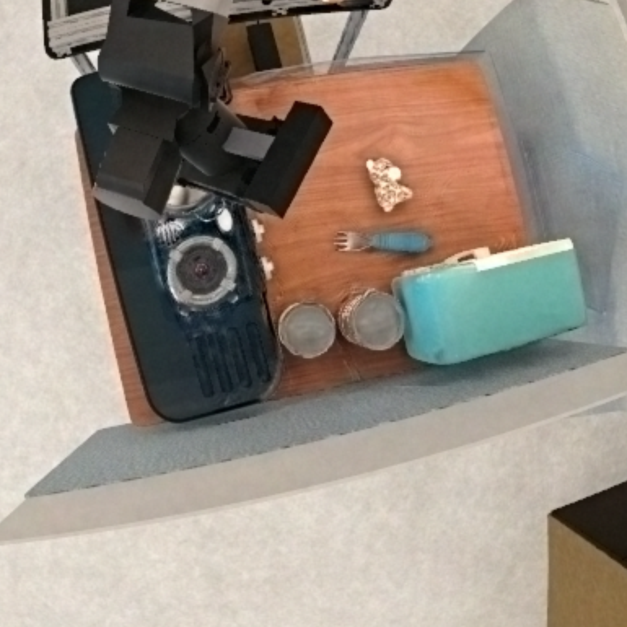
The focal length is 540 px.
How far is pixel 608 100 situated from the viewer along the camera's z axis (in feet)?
2.142

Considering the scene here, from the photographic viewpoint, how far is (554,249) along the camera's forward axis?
1.879 feet

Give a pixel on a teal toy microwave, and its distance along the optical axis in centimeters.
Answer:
(486,321), 56.0 centimeters

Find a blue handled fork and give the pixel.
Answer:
(417,245)

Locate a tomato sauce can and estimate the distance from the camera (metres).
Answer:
(368,329), 0.625 metres

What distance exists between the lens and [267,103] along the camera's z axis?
2.232 ft

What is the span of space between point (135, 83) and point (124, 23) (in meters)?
0.041

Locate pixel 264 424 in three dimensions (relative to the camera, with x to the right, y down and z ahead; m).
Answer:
(-0.054, 0.125, 0.598)

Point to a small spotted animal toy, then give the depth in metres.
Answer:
(383, 178), 0.673 metres

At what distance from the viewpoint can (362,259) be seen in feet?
2.293

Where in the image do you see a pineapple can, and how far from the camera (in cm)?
(303, 336), 64.1 cm

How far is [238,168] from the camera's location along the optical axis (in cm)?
45.1

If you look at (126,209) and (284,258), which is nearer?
(126,209)

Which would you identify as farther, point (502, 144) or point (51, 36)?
point (502, 144)

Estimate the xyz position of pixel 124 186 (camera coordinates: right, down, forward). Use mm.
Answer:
(-126, -87, 343)

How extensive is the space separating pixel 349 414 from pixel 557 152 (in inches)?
20.06

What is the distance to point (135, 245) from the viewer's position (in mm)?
618

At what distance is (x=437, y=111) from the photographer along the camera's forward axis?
71.2cm

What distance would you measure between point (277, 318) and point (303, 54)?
0.831 metres

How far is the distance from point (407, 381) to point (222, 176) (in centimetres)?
35.1

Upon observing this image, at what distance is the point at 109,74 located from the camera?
0.308m

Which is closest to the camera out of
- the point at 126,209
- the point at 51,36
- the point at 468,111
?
the point at 126,209
